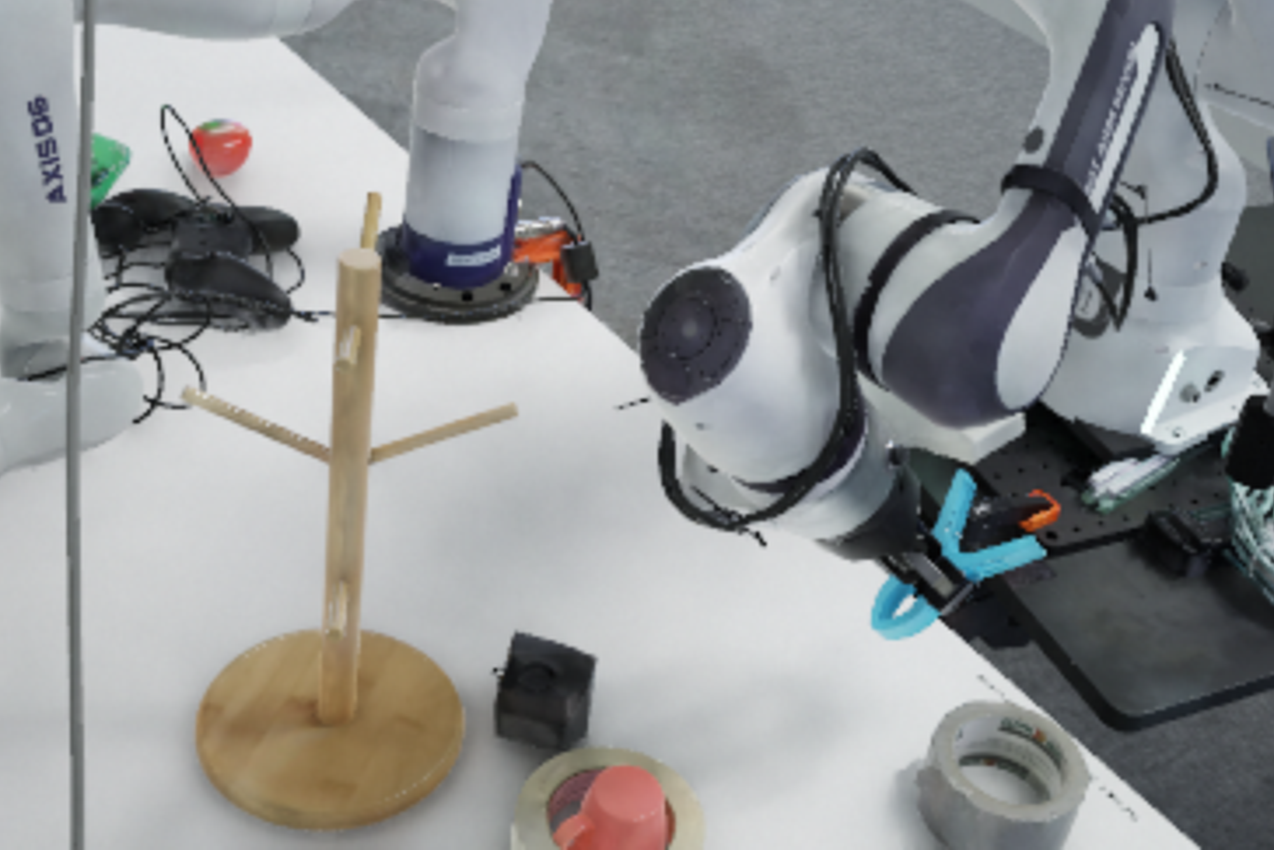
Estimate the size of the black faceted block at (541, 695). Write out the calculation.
Real span ≈ 6.7 cm
Edge pixels: (532, 744), (553, 640)
Apparent span = √((553 − 532)² + (744 − 640)²) = 106 px
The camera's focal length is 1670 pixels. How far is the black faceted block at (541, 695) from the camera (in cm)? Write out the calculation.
Depth = focal length × real span ÷ apparent span = 1670 × 6.7 ÷ 106 = 105.6 cm
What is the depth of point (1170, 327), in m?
1.349
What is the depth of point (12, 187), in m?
1.090
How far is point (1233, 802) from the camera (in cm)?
216.8
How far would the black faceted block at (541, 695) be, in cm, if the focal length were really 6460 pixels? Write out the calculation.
Depth = focal length × real span ÷ apparent span = 6460 × 6.7 ÷ 106 = 408.3 cm
